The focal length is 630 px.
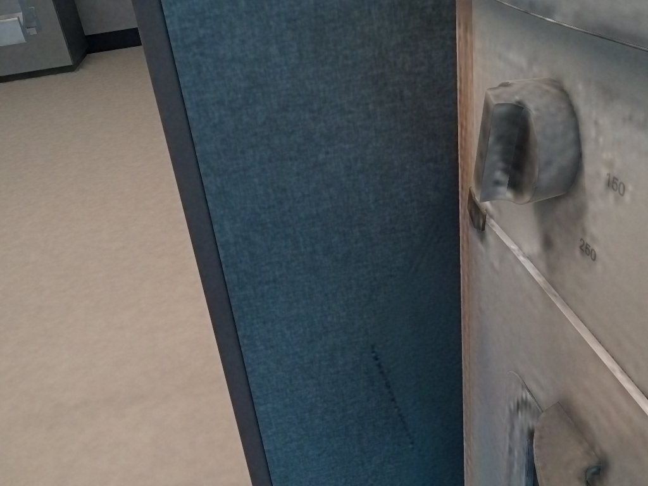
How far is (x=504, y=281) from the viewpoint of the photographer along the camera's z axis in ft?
0.850

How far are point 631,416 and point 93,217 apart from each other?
166.9 centimetres

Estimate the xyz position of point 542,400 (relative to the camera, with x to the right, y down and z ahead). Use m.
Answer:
(0.083, 0.060, 0.241)

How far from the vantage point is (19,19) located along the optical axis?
0.177 meters

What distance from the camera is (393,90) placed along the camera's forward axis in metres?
0.438

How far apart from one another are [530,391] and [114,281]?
4.110 ft

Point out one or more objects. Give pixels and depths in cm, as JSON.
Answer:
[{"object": "gray stove knob", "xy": [516, 133], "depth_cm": 19.0}]

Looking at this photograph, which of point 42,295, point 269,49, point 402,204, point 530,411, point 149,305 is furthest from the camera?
point 42,295

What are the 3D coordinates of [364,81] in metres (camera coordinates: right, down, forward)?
(0.028, -0.110, 0.432)

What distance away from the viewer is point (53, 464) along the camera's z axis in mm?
944

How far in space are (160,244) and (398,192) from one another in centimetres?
113.0

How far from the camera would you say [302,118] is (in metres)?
0.437

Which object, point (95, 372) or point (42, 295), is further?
point (42, 295)

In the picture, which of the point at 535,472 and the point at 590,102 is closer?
the point at 590,102

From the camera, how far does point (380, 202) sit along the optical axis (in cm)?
47.1

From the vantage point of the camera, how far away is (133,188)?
182.7 centimetres

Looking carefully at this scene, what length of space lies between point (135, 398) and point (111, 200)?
863 millimetres

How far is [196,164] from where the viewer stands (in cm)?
43.8
